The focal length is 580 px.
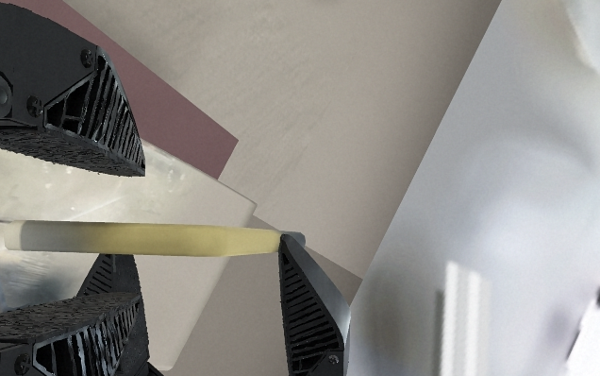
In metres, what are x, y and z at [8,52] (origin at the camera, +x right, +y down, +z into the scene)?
(-0.057, -0.026, 0.121)

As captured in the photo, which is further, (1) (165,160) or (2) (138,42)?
(2) (138,42)

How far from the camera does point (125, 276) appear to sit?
274mm

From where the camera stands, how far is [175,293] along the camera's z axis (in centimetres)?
79.9

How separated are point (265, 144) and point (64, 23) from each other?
1.011 metres

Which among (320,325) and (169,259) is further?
(169,259)

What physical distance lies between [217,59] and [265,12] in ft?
0.752

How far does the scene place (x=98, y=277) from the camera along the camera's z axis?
26.6 centimetres

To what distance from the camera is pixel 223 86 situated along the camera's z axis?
174.9 cm

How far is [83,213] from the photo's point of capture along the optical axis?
2.058ft

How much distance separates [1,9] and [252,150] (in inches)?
73.24

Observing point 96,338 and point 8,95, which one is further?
point 96,338

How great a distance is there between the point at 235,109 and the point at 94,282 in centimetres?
159.2

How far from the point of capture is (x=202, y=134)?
1.446m

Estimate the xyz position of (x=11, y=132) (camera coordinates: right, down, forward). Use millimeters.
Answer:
(-63, -12, 133)

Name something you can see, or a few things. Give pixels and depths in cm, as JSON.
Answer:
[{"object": "yellow rounded slab", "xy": [132, 235], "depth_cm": 17.6}]

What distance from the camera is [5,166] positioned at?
0.540 metres

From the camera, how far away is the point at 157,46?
1504mm
